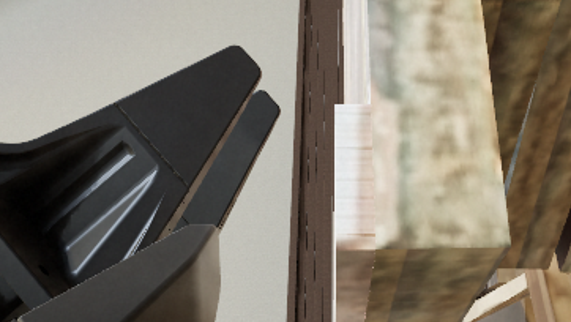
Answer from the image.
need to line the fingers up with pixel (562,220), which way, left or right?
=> Pixel (562,220) lies to the gripper's right.
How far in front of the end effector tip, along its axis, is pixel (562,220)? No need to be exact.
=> Moving straight along its axis, the tool tip reaches the level of pixel (562,220) after 12 cm.
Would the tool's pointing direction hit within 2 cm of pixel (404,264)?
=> Yes.
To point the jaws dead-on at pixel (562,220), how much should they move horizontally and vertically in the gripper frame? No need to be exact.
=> To line the gripper up with pixel (562,220) in its own frame, it should move 5 cm right and 5 cm down.
